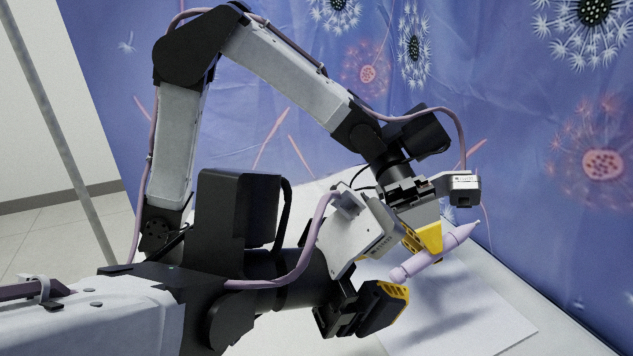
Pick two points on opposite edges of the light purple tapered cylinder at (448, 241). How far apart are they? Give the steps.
Real size ~ 12.4 cm
Edges: (403, 273), (479, 220)
Apparent size = sqrt((479 - 403)**2 + (273 - 220)**2) = 93 px
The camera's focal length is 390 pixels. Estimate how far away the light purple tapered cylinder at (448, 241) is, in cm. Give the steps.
Depth = focal length * real size / apparent size = 390 * 12.4 / 93 = 52.0 cm
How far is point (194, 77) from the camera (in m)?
0.485
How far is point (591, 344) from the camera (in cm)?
51.9
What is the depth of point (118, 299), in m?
0.198
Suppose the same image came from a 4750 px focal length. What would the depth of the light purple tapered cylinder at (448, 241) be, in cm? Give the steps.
Depth = focal length * real size / apparent size = 4750 * 12.4 / 93 = 633.3 cm
